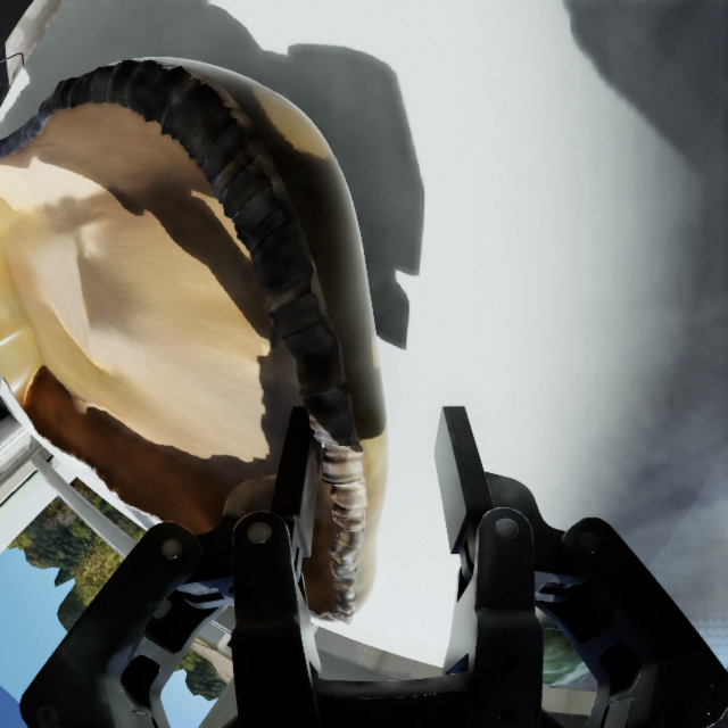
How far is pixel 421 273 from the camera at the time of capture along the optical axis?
11.3 centimetres

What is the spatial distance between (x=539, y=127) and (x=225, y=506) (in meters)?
0.12

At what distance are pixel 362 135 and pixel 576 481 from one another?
14.5 cm

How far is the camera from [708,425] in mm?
92

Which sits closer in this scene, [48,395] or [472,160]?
[472,160]

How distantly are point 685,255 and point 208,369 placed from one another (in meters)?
0.18

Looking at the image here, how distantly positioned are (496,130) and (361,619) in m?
0.40

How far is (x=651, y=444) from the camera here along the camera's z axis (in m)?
0.11

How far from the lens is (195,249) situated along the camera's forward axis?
0.12 metres

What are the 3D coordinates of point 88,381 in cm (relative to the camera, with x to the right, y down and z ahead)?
(-22.4, 1.4, 25.1)

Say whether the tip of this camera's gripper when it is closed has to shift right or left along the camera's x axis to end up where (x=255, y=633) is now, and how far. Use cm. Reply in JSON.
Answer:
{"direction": "left", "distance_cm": 2.2}

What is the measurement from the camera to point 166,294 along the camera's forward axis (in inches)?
5.70

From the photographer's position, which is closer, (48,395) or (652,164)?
(652,164)

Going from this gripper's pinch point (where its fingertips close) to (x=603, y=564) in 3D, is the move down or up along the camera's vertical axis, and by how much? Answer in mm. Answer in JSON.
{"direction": "down", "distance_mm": 21}

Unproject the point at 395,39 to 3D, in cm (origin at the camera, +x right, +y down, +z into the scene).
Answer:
(0.9, -8.8, 7.6)

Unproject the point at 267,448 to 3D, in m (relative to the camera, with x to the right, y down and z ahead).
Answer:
(-0.045, 0.040, 0.172)

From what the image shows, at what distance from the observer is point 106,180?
120 mm

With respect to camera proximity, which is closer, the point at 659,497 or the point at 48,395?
the point at 659,497

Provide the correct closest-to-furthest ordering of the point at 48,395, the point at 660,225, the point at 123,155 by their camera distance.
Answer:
1. the point at 660,225
2. the point at 123,155
3. the point at 48,395

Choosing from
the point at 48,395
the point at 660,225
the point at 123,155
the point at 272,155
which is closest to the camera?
the point at 272,155

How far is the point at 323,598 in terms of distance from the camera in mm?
160

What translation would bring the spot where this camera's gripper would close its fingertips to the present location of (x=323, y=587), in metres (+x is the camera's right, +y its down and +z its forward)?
(-0.024, 0.091, 0.050)

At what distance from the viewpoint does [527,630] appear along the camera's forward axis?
4.8cm

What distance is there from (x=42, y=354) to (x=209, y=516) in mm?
266

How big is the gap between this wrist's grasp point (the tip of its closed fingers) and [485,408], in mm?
42

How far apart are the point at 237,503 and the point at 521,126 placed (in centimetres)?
11.7

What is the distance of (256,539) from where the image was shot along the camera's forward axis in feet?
0.22
